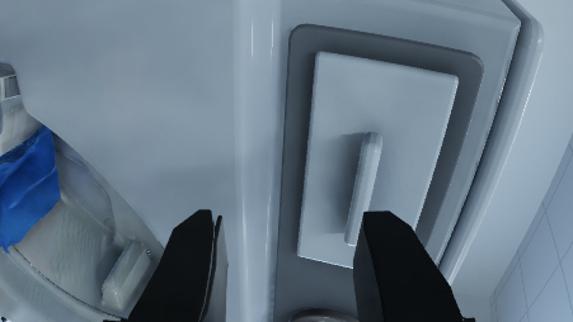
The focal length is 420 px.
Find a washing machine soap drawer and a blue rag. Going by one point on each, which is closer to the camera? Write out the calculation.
Washing machine soap drawer: pixel (352, 109), depth: about 14.6 cm
Blue rag: pixel (6, 183), depth: about 33.9 cm
Depths: 14.6 < 33.9
Closer to the camera: washing machine soap drawer
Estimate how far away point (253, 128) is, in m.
0.157
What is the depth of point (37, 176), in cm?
35.8
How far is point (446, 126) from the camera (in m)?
0.139
